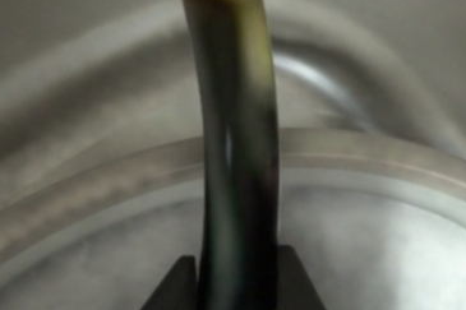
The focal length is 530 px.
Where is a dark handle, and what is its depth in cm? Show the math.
Location: (234, 265)
Endpoints: (203, 213), (279, 209)
Size in the image = √((279 - 203)² + (213 - 209)²) = 76 px
Real size ≈ 1.5 cm
Distance = focal length × real size / size in the image = 530 × 1.5 / 76 = 10.5 cm
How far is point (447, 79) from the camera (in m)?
0.211
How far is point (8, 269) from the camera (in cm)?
12.3
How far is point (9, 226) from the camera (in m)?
0.117
